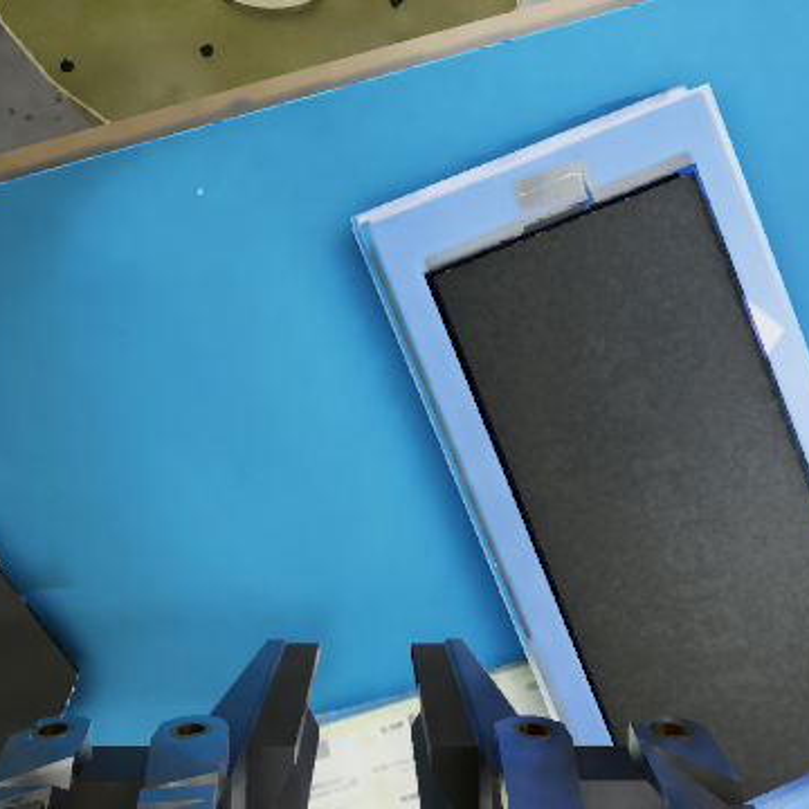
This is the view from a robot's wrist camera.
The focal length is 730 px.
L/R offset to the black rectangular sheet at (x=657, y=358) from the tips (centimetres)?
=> 8.1 centimetres right
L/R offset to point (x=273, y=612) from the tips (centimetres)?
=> 2.7 centimetres left
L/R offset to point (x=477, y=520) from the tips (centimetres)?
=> 3.0 centimetres right
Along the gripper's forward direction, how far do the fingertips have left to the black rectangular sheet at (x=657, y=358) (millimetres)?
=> roughly 37 millimetres
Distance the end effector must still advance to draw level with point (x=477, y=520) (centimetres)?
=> roughly 3.5 centimetres
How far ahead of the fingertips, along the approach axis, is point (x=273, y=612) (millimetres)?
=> roughly 49 millimetres
